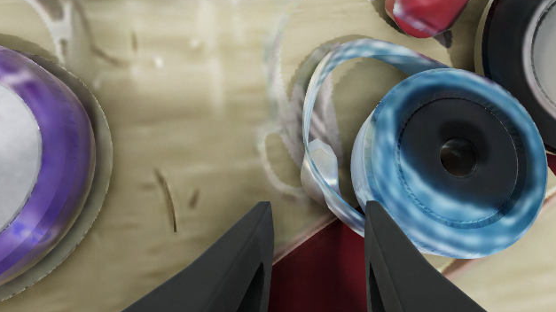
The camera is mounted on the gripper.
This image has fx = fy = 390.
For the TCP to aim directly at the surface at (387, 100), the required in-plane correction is 1 in right and 1 in up.
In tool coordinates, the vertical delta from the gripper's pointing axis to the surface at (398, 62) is 1 in up.
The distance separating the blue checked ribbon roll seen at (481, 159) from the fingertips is 2 in.
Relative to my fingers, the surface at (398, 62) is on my right.
